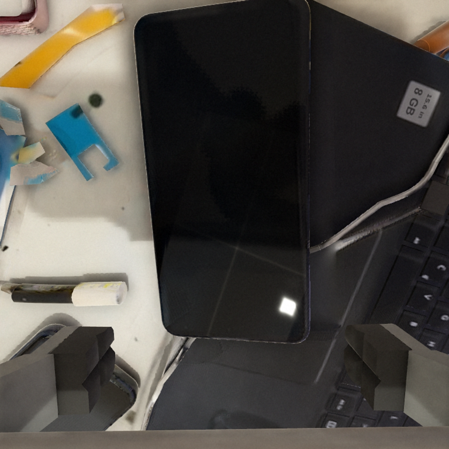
Input: Which is nearer the gripper: the black phone at pixel 256,180, or the blue sticker film at pixel 73,127?
Output: the black phone
Input: Which is nearer the gripper: the yellow-orange tape strip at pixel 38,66, or the crumpled film scrap at pixel 20,173?
Output: the crumpled film scrap
Input: Which is nearer the gripper: the surface at 351,207, or the white cable at pixel 438,156?
Output: the surface at 351,207
Input: Which is nearer the gripper: the surface at 370,127, or the surface at 282,172?
Output: the surface at 282,172
